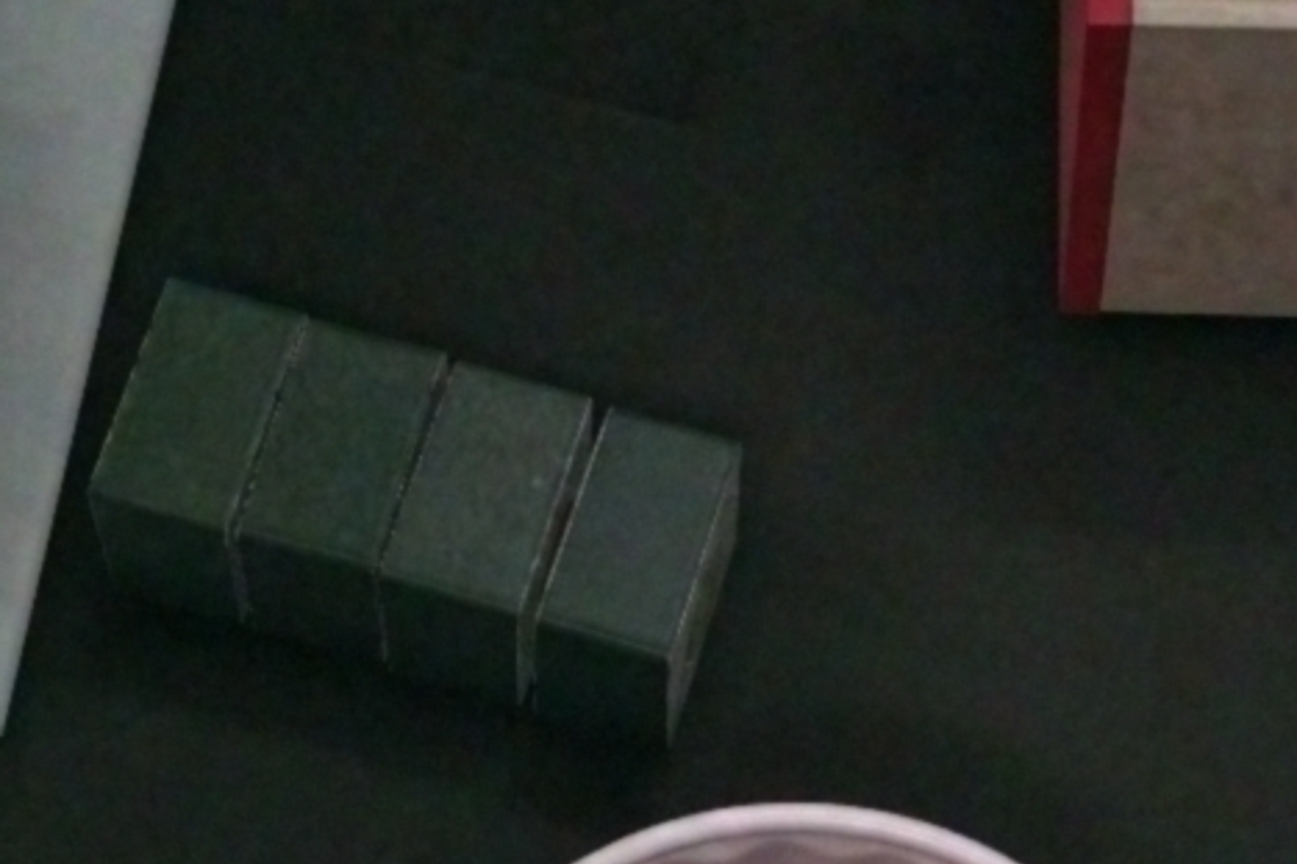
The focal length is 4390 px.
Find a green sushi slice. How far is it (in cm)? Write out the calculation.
Position in the image: (193, 418)
Endpoints: (158, 599), (220, 288)
Apparent size = √((220 − 158)² + (599 − 288)²) = 317 px
Real size ≈ 4.9 cm
Depth = focal length × real size / apparent size = 4390 × 4.9 / 317 = 67.9 cm
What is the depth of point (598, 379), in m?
0.680
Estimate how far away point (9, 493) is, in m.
0.661
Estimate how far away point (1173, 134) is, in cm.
63.1
